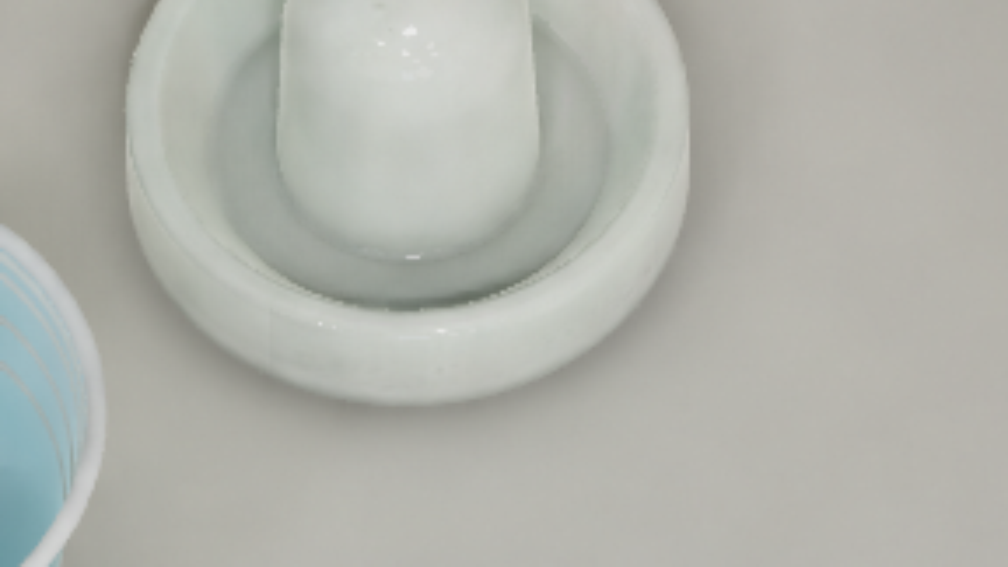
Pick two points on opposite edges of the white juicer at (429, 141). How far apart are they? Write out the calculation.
Physical size ≈ 9.9 cm
Edges: (126, 141), (689, 141)
Size in the image = 689 − 126 = 563 px
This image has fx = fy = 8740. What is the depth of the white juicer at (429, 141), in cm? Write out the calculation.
Distance from the camera = focal length × physical size ÷ size in the image = 8740 × 9.9 ÷ 563 = 153.7 cm
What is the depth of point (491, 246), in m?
1.54
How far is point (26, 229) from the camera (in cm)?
155.0
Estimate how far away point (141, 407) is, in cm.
152.9
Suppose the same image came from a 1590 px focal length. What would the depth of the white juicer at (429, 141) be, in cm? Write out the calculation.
Distance from the camera = focal length × physical size ÷ size in the image = 1590 × 9.9 ÷ 563 = 28.0 cm
